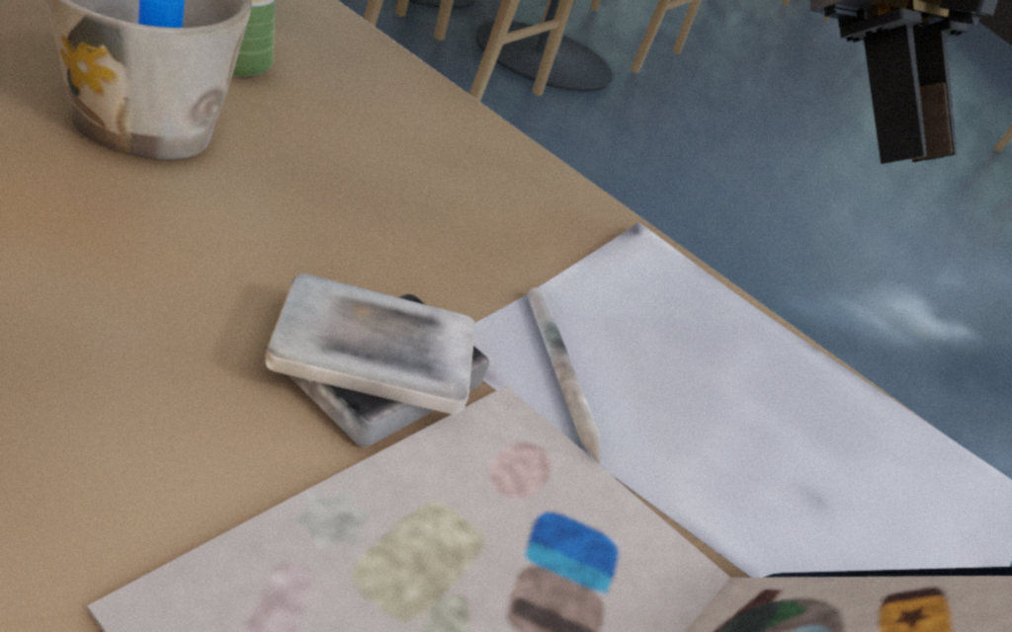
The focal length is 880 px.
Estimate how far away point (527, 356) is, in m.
0.485
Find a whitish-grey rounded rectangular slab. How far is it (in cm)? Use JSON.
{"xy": [347, 355], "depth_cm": 40.3}
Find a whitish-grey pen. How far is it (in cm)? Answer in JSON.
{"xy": [549, 327], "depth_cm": 49.3}
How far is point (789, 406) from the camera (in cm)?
52.2
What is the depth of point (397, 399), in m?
0.401
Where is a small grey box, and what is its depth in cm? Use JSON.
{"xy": [372, 416], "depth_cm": 39.2}
